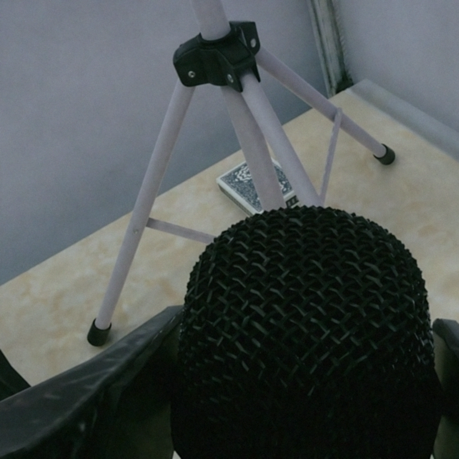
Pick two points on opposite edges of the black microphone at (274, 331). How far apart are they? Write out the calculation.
Physical size ≈ 4.0 cm
Endpoints: (179, 331), (432, 331)
Size in pixels = 432 − 179 = 253 px
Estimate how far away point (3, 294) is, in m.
0.724
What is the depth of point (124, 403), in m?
0.098
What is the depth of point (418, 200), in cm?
69.3
